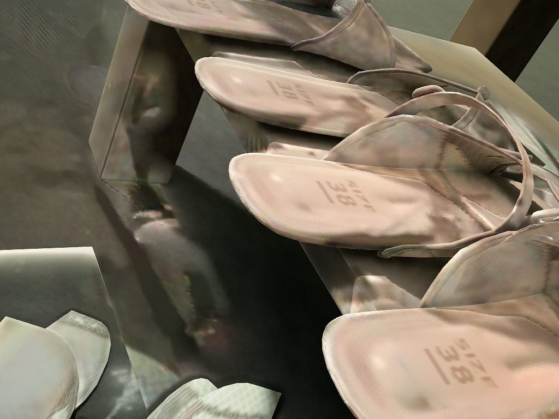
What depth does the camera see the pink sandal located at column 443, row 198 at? 37.6 cm
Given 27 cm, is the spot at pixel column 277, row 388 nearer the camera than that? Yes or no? no
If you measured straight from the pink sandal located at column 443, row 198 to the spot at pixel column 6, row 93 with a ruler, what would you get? 48.6 cm
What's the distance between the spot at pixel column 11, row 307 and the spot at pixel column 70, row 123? 25.8 cm
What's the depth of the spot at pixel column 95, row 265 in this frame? 54.0 cm
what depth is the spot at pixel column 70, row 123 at 68.0 cm
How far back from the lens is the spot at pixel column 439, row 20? 162.2 cm
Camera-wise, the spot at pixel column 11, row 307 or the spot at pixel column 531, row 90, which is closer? the spot at pixel column 11, row 307
